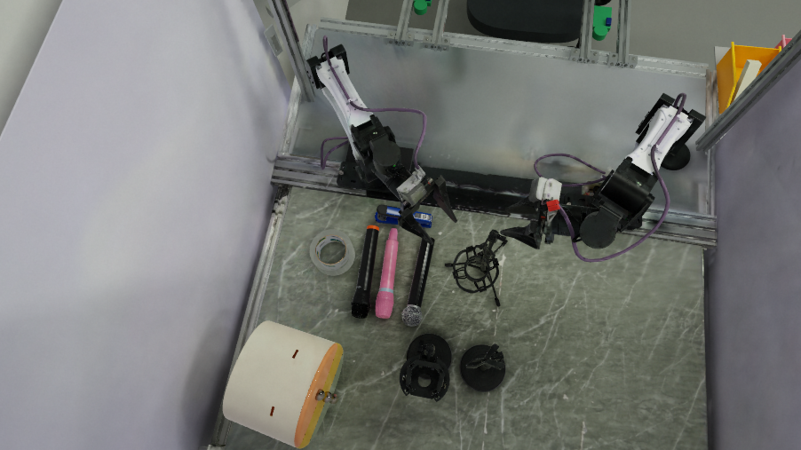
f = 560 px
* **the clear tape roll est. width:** 0.11 m.
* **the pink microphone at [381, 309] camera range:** 1.38 m.
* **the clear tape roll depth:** 1.43 m.
